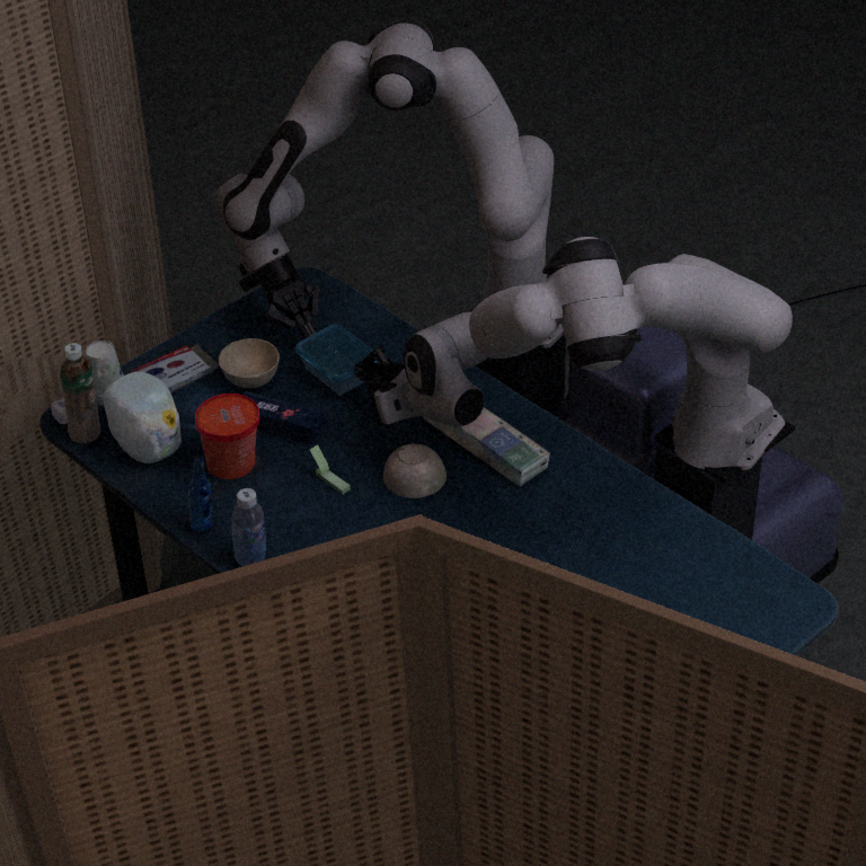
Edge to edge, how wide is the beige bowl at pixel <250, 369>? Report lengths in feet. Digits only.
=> 0.4
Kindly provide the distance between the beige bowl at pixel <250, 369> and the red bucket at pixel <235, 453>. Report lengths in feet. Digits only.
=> 1.0
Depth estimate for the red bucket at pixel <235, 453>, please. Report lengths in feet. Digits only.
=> 11.8
